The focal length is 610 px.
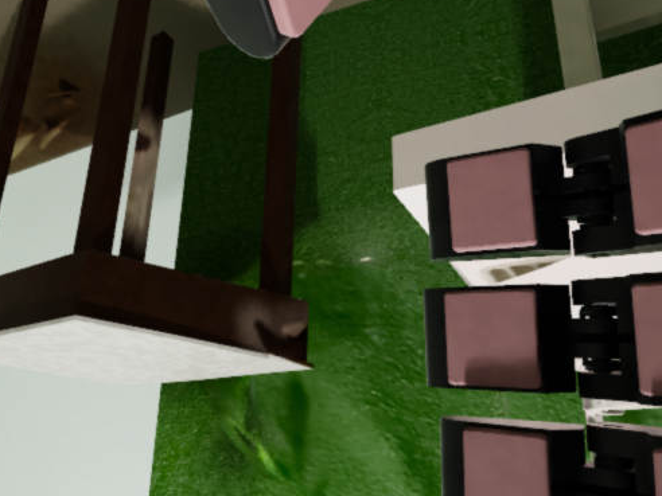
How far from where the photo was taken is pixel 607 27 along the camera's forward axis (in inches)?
30.62

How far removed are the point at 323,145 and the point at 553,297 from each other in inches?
40.37

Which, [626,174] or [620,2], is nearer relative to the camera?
[626,174]

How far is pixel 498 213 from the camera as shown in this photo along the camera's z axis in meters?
0.161

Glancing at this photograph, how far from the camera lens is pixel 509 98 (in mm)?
1084

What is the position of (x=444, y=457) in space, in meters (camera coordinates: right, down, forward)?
(0.027, 0.053, 0.163)

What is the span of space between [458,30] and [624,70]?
0.274m

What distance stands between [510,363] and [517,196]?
0.040m

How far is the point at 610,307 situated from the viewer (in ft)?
0.532

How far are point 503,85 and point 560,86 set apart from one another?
0.082m

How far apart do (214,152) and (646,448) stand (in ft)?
3.826

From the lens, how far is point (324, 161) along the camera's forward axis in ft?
3.777

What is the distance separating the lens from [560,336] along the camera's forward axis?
16.5 centimetres

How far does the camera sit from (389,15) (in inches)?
48.45

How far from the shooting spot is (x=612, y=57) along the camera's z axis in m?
1.055

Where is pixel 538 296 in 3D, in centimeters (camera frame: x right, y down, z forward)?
(4.7, 1.2, 16.1)

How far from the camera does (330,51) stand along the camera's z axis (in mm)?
1246

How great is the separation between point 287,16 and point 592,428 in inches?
4.53

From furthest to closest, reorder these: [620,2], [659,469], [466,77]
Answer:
[466,77]
[620,2]
[659,469]

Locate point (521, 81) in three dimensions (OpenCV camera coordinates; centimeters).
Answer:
(29.3, -26.9, 108.9)

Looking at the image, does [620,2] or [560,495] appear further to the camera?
[620,2]

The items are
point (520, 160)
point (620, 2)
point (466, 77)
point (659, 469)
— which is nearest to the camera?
point (659, 469)

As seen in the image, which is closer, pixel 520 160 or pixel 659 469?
pixel 659 469
